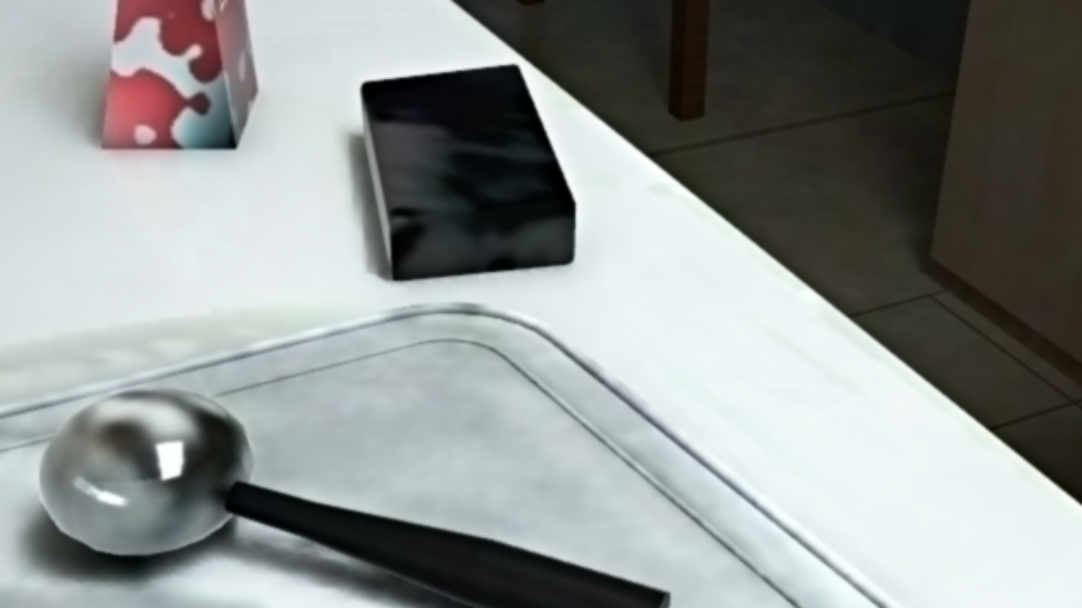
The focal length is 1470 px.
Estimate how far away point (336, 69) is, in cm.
68.1
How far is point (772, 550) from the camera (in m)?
0.402
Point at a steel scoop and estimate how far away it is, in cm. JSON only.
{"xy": [142, 459], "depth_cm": 37.1}
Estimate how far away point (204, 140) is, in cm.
60.4
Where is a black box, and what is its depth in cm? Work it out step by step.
Position in the image: (447, 169)
Opposite edges: (373, 184), (557, 162)
Apparent size = sqrt((557 - 373)^2 + (184 - 162)^2) = 185 px
Physical size ≈ 6.8 cm
Distance from the camera = focal length * physical size / apparent size = 1470 * 6.8 / 185 = 54.0 cm
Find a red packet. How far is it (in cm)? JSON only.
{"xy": [188, 6], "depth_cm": 56.6}
